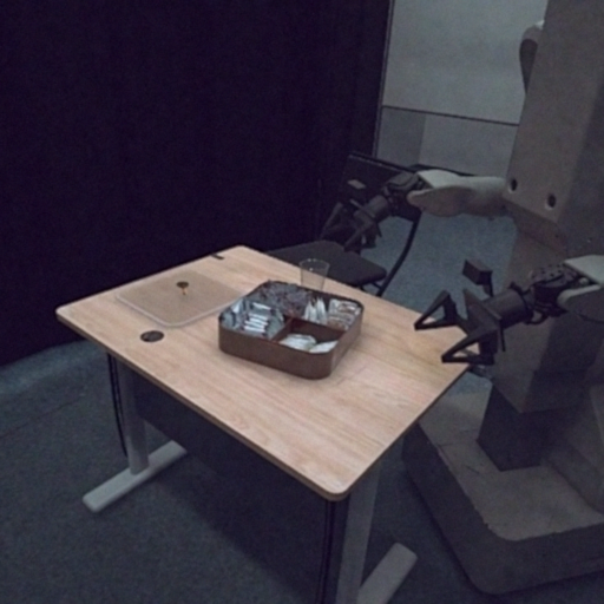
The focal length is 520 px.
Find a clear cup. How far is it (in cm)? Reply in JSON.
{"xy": [316, 274], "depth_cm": 124.2}
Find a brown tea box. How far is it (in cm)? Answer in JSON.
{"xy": [258, 355], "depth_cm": 101.9}
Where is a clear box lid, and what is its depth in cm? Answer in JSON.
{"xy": [190, 288], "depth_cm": 130.1}
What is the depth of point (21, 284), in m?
1.971
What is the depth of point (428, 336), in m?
1.170
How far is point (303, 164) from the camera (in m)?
2.999
